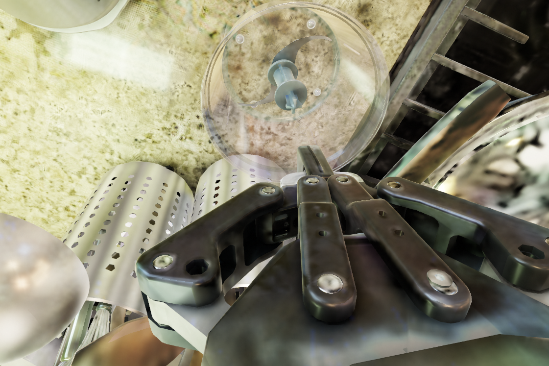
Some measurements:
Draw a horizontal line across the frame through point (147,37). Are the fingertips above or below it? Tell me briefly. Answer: The fingertips appear below point (147,37) in the frame.
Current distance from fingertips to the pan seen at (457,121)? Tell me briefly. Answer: I estimate 121 mm.
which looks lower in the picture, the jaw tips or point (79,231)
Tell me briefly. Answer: In the picture, point (79,231) appears lower than the jaw tips.
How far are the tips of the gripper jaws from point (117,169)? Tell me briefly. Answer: Something like 261 mm.
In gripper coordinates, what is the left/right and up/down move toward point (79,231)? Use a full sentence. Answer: The gripper should go 181 mm to the left and 98 mm down.
